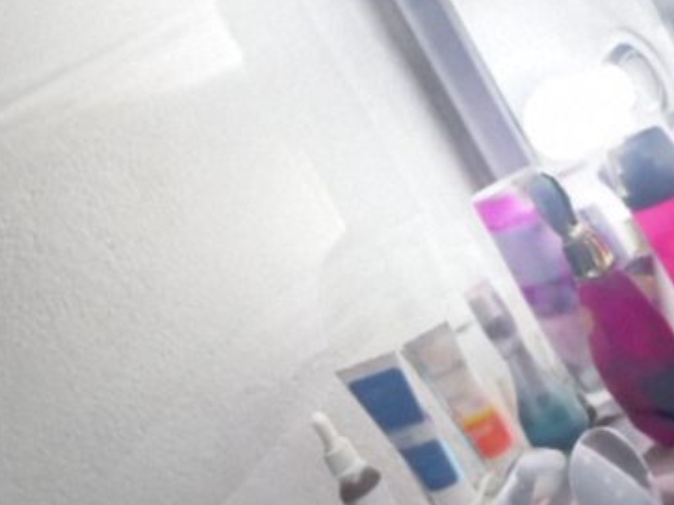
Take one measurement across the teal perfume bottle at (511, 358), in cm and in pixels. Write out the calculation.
Actual size ≈ 12.9 cm
Endpoints: (464, 288), (570, 447)
Size in the image = sqrt((570 - 464)^2 + (447 - 288)^2) = 191 px
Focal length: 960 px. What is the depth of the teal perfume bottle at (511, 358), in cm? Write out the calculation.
Depth = focal length * actual size / size in the image = 960 * 12.9 / 191 = 64.8 cm
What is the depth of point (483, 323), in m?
0.646
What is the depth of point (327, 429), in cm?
63.0
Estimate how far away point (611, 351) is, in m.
0.560
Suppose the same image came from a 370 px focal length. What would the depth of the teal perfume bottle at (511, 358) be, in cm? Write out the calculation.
Depth = focal length * actual size / size in the image = 370 * 12.9 / 191 = 25.0 cm
